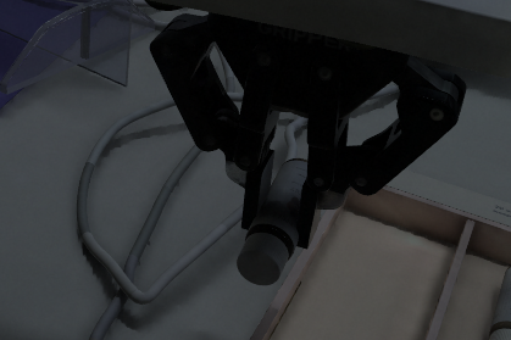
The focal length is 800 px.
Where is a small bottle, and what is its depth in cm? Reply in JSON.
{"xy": [270, 260], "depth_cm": 35.9}
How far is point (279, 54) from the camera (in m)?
0.33
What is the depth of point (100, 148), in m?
0.60
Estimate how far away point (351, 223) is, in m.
0.56
